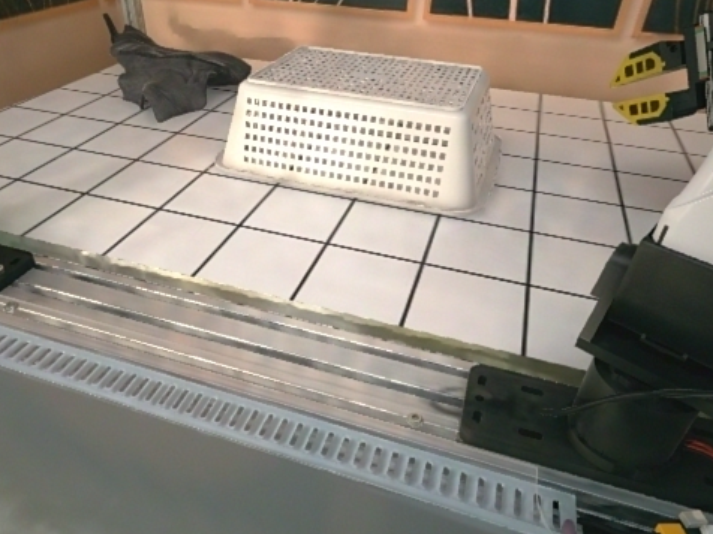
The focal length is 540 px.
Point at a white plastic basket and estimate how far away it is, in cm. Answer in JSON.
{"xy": [462, 160], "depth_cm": 59.1}
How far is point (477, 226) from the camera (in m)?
0.589
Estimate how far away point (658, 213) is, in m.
0.621
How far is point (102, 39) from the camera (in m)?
1.109
